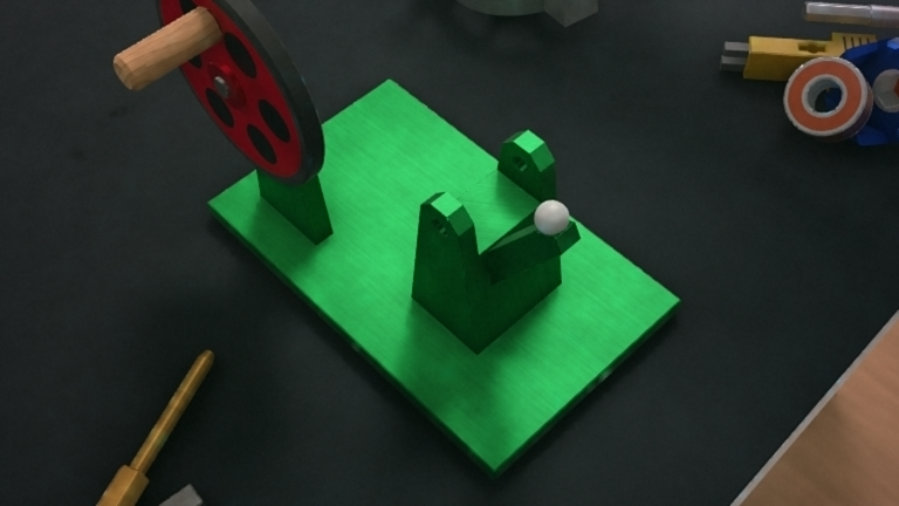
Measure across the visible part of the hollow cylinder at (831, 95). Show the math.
Physical size ≈ 4.3 cm
Edge pixels: (799, 128), (857, 70)
Size in the image = √((857 - 799)² + (128 - 70)²) = 82 px
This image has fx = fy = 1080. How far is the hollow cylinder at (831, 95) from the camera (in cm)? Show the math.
Depth = focal length · physical size / size in the image = 1080 · 4.3 / 82 = 56.6 cm
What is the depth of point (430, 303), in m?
0.529
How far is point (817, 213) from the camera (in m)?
0.585
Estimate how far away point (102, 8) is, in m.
0.693
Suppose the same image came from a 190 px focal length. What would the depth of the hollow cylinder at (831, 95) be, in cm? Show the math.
Depth = focal length · physical size / size in the image = 190 · 4.3 / 82 = 10.0 cm
